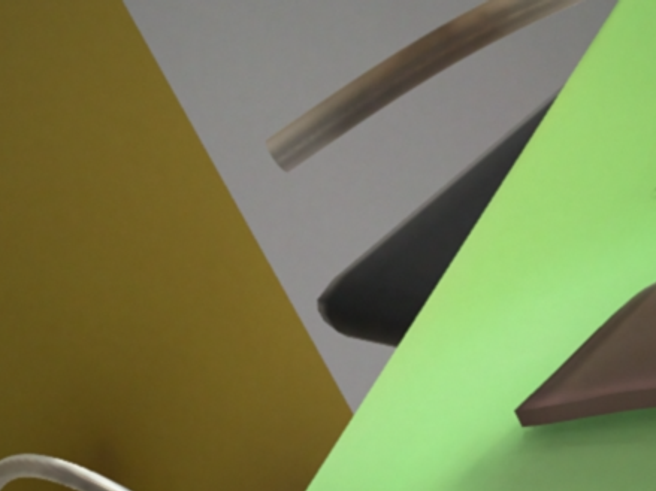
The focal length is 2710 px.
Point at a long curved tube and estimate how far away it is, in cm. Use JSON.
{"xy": [381, 88], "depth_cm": 121.3}
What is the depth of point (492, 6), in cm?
120.0
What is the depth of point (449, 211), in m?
1.752
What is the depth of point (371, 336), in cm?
170.9
